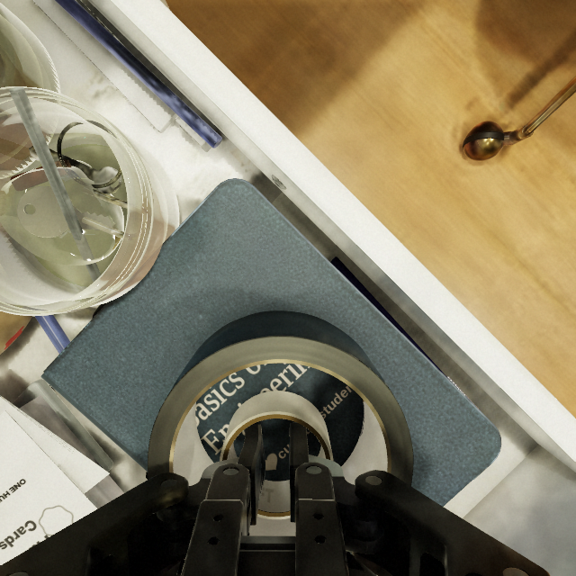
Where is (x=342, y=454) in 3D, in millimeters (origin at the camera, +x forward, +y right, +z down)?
(214, 25, 78)

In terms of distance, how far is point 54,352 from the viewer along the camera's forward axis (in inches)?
9.32

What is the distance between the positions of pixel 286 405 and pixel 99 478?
9.8 centimetres

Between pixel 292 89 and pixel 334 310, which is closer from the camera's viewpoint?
pixel 334 310

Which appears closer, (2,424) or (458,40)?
(2,424)

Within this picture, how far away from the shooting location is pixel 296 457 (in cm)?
16.3

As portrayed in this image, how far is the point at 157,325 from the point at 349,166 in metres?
0.565

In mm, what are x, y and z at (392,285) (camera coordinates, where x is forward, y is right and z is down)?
(187, 43, -1)

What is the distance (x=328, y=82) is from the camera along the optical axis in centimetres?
70.0

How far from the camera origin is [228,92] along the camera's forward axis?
170 mm

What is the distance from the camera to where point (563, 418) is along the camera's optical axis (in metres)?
0.183

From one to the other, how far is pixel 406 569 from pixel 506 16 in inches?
31.60

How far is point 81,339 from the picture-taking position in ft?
0.685

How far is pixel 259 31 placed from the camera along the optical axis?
692 mm

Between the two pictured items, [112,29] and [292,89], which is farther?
[292,89]

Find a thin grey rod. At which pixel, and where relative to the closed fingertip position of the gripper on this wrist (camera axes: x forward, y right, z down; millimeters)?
(48, 164), offset (-20, -87, -115)

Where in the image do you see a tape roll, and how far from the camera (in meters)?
(302, 414), 0.180 meters

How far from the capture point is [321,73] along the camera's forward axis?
2.292 ft

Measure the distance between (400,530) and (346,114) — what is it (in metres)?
0.662
